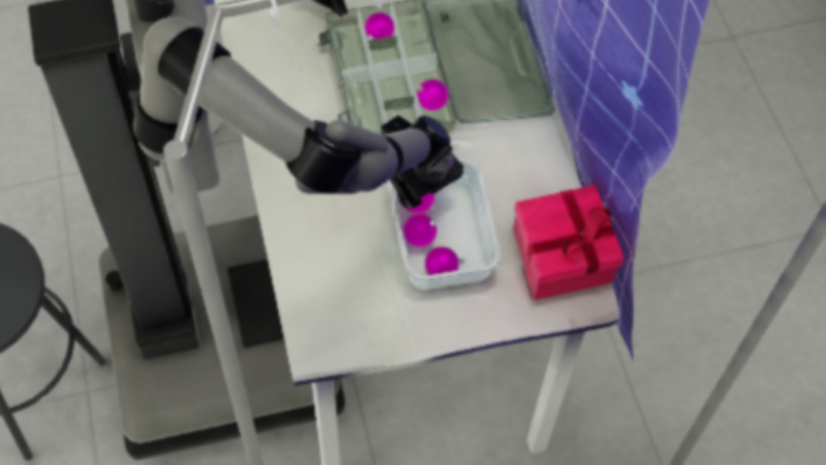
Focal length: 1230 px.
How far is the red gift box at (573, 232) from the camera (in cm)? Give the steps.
Real size ≈ 14.7 cm
Edge pixels: (524, 244), (610, 224)
Size in the image = √((610 - 524)² + (244 - 224)²) = 88 px
Distance from the camera = focal length · real size / size in the image = 1230 · 14.7 / 88 = 205.5 cm
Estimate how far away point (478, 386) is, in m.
2.780
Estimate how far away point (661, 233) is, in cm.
296.3
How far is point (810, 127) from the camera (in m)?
3.100
